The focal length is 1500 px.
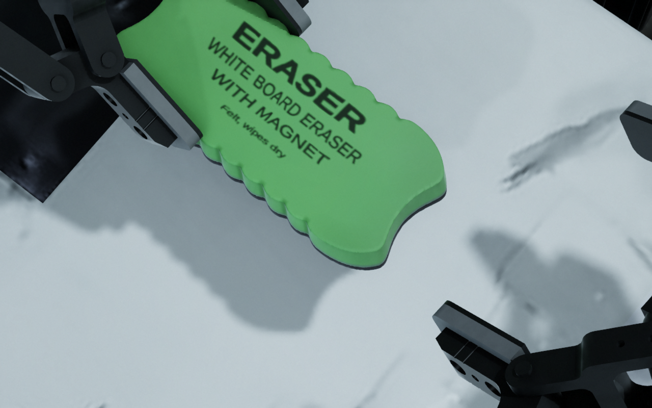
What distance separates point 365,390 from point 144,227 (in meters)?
0.108

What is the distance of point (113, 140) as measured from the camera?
601mm

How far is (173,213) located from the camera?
1.942 ft

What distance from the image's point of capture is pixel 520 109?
606mm

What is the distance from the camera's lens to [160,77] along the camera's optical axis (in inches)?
20.75

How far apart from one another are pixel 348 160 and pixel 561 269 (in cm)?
11.7

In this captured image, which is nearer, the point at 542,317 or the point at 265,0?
the point at 265,0

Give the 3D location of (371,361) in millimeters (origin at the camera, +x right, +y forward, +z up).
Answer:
(17, 574, -60)

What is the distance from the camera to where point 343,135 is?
517 mm

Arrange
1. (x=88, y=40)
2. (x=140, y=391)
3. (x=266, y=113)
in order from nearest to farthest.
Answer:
(x=88, y=40) → (x=266, y=113) → (x=140, y=391)

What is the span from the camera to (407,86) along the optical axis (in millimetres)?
609

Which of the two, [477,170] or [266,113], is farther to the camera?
[477,170]

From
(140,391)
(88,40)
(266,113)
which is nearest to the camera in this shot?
(88,40)

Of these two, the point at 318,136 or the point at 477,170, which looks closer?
the point at 318,136

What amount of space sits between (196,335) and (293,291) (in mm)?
41

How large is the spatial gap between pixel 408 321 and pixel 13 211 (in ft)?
0.531

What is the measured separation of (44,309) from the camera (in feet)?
1.903

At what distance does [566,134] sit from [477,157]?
0.037 m

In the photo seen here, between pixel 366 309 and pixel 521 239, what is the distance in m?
0.067

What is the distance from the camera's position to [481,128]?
60.3 centimetres

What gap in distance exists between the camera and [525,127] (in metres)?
0.603

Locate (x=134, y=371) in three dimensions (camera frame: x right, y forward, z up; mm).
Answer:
(-73, 573, -64)

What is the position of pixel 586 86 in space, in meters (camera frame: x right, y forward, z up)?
(0.106, 0.609, 0.048)
